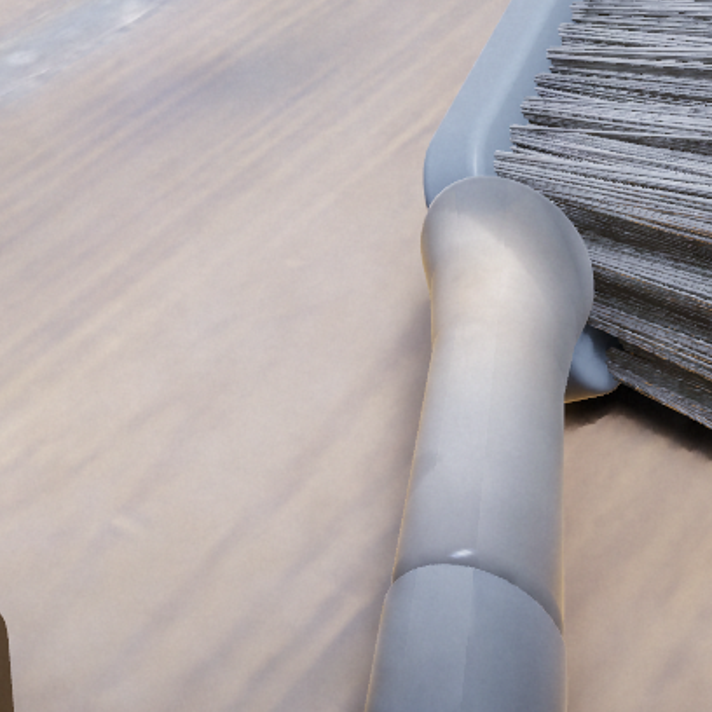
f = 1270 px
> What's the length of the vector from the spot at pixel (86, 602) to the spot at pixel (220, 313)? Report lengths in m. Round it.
Approximately 0.05 meters.
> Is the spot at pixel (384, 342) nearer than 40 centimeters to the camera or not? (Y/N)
Y.
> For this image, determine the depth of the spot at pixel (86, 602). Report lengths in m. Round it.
Approximately 0.13 meters.
